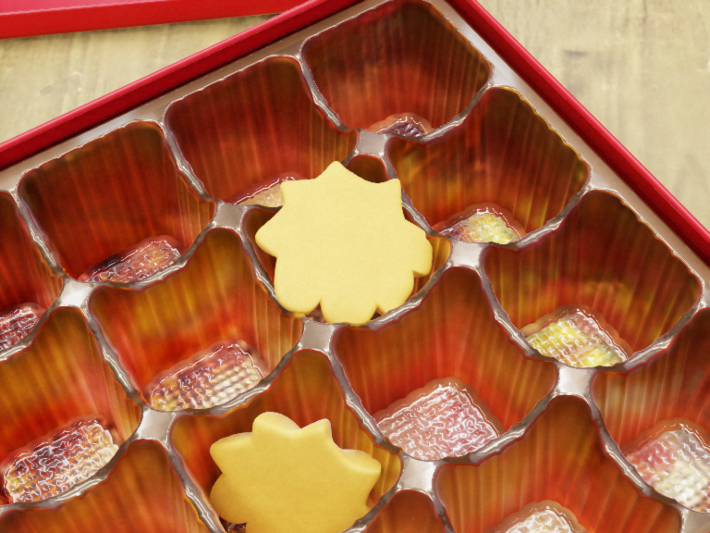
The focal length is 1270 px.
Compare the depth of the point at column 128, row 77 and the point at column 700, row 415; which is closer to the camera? the point at column 700, row 415
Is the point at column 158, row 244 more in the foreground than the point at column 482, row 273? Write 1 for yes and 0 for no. 0
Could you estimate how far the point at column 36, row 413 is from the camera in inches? approximately 13.0 inches
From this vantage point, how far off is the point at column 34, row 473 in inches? approximately 13.2 inches
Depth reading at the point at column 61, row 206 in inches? approximately 13.7 inches
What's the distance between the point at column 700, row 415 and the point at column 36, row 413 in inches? approximately 6.8 inches
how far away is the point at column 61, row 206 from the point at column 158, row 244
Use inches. approximately 1.5 inches
